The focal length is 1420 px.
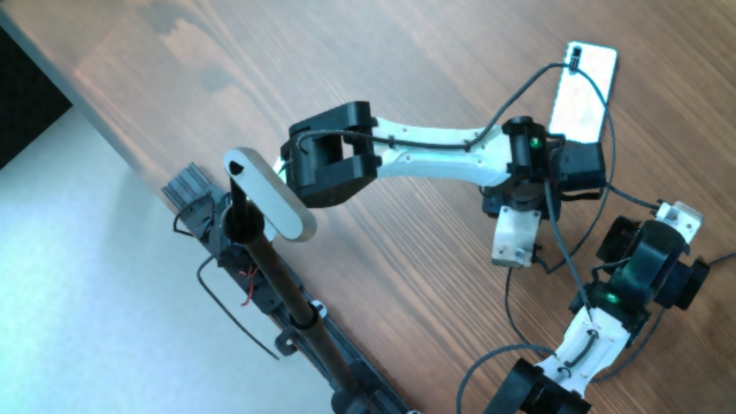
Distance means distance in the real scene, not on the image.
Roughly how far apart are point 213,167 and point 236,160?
99.5 centimetres

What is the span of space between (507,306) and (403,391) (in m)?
0.187

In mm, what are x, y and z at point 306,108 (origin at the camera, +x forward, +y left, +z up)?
(2065, 90, 143)

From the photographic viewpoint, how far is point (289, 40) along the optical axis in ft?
6.872

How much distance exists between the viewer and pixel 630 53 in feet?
6.679

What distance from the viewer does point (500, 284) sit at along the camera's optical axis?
6.461ft

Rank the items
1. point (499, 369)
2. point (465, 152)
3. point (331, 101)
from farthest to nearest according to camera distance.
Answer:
1. point (331, 101)
2. point (499, 369)
3. point (465, 152)

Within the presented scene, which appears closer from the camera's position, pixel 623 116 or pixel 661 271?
pixel 661 271

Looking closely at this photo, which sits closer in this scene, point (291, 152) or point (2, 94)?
point (291, 152)

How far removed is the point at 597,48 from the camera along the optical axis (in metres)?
2.034

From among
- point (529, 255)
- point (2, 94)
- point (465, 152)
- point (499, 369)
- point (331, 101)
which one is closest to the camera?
point (465, 152)

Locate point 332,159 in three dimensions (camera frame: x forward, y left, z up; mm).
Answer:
(1636, 40, 55)

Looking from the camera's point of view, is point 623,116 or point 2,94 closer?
point 623,116

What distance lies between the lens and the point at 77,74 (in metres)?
2.116

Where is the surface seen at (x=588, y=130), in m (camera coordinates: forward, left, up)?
(2.004, -0.311, 0.108)

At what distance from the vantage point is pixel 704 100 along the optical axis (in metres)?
2.007

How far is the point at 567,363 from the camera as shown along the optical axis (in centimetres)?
151.9

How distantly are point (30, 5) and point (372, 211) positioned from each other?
0.620 meters

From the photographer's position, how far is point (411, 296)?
6.490ft

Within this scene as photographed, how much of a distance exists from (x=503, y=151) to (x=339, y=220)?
41.3 cm

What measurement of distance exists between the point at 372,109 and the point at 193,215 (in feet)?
0.980

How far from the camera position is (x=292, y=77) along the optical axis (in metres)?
2.079

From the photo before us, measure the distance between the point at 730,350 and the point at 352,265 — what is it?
530mm
